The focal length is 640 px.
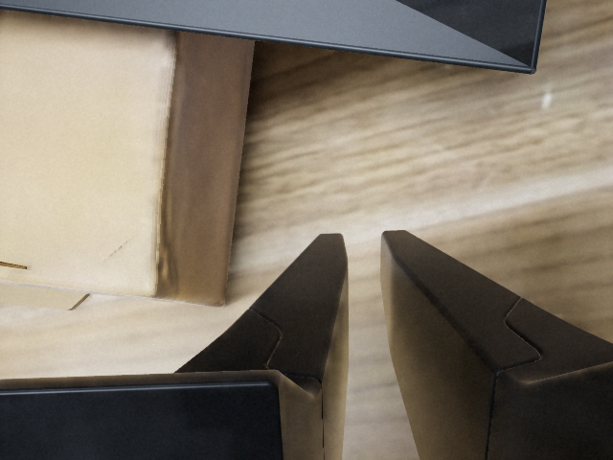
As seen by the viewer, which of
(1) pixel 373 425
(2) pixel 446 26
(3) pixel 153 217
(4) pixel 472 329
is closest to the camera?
(4) pixel 472 329

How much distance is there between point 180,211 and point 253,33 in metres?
0.05

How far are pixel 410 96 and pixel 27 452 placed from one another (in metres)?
0.17

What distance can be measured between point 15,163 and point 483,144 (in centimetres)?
12.2

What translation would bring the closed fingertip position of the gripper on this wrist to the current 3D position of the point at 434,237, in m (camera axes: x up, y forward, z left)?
(0.003, 0.070, -0.027)

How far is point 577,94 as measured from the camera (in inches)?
7.07

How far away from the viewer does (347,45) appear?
0.11 m

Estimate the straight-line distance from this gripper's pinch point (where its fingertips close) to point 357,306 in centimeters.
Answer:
7.3

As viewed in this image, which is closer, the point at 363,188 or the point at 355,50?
the point at 355,50

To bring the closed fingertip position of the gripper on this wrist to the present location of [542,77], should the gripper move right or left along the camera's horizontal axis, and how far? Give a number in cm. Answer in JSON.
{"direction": "right", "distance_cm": 5.8}

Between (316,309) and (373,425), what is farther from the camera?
(373,425)

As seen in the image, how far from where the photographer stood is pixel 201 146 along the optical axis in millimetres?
158

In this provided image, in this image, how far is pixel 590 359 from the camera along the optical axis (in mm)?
60

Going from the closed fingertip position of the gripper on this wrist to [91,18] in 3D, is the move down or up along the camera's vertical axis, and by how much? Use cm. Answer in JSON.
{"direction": "up", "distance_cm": 4.5}

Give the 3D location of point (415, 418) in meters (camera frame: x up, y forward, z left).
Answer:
(-0.026, 0.089, -0.015)

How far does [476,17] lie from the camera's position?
0.337ft

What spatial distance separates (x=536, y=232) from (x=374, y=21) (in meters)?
0.09

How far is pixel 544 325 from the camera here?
2.67 inches

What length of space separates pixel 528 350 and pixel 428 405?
0.076 feet

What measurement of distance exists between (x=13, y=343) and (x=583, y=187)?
0.18 metres

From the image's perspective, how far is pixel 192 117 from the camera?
0.15 metres

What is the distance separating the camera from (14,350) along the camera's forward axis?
0.20 metres

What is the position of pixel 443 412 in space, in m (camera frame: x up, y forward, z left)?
(-0.022, 0.076, -0.016)

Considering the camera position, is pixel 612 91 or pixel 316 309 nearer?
pixel 316 309

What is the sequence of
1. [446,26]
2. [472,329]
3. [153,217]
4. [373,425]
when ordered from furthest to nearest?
[373,425]
[153,217]
[446,26]
[472,329]

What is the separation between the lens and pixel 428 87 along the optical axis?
18.8 centimetres

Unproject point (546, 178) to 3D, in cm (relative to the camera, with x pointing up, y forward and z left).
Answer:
(1.4, 17.8, -6.7)
